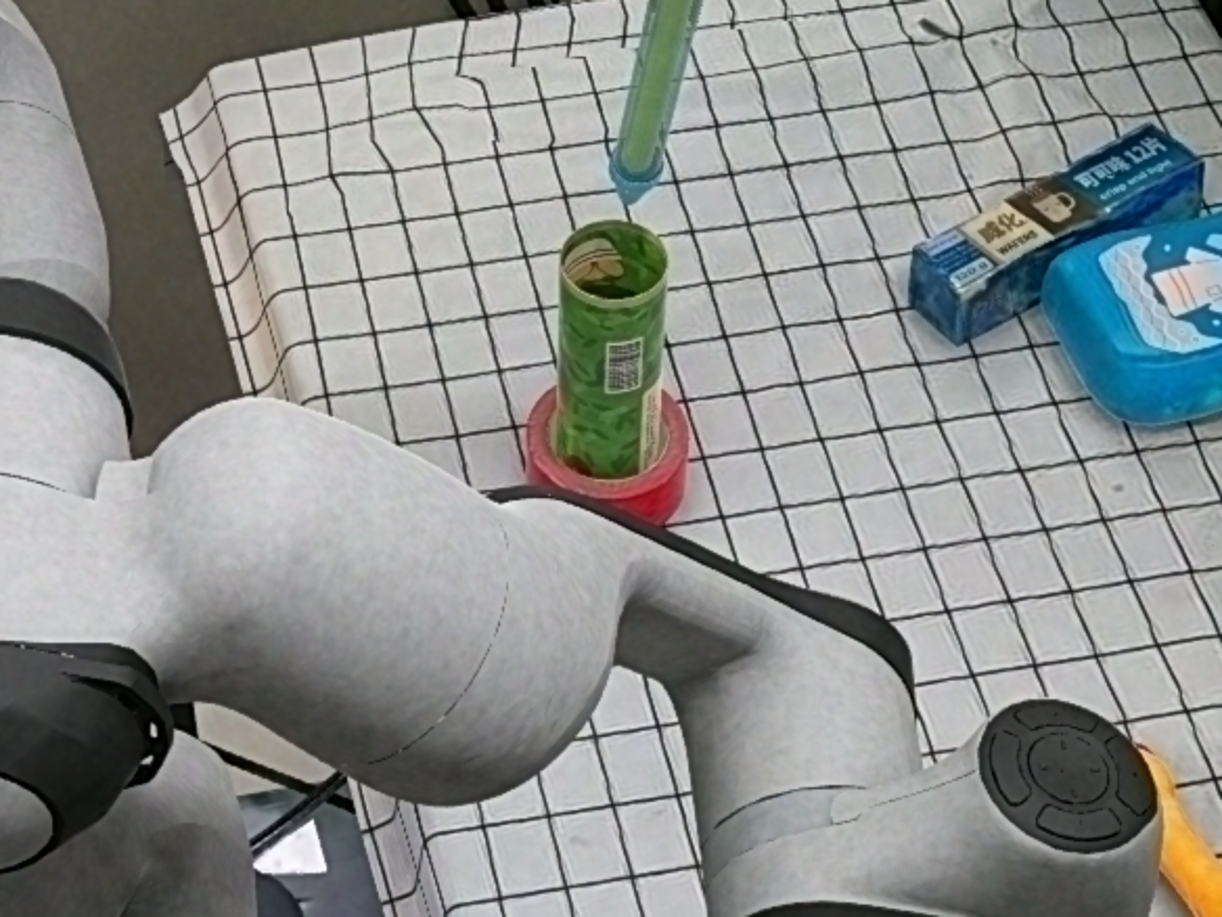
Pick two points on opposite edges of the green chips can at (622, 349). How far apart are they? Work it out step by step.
Actual size ≈ 6.3 cm
Endpoints: (557, 348), (663, 350)
Size in the image = √((663 − 557)² + (350 − 348)²) = 106 px
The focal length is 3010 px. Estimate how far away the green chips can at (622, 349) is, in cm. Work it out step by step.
Depth = focal length × actual size ÷ size in the image = 3010 × 6.3 ÷ 106 = 178.9 cm
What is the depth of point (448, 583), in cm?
101.5
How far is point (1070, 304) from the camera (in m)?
1.915
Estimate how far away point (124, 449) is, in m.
1.060
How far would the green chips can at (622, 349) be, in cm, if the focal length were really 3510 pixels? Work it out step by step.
Depth = focal length × actual size ÷ size in the image = 3510 × 6.3 ÷ 106 = 208.6 cm
